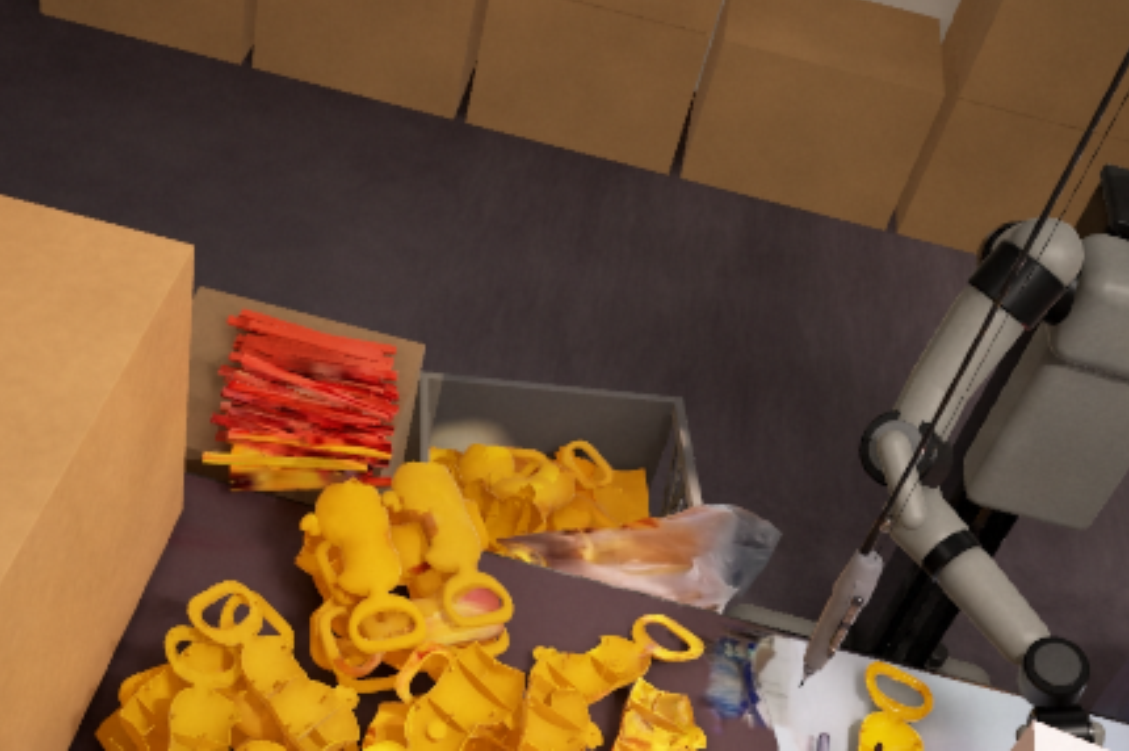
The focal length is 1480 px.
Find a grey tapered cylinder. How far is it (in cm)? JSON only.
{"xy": [825, 647], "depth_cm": 162.9}
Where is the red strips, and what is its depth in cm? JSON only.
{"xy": [319, 395], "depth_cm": 192.6}
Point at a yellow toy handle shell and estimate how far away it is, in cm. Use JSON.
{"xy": [888, 728], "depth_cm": 175.7}
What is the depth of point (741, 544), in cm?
203.8
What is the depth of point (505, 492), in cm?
214.3
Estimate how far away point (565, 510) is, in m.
2.194
